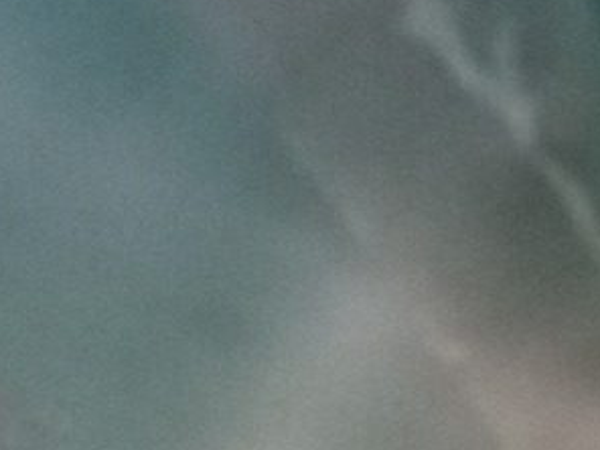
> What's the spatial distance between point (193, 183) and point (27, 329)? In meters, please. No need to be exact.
0.03 m.
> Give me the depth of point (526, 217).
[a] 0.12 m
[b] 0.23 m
a
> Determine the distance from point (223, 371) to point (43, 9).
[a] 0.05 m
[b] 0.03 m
a
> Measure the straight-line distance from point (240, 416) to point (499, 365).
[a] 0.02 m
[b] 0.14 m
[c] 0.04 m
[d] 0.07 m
c
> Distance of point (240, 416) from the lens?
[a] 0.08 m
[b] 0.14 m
b
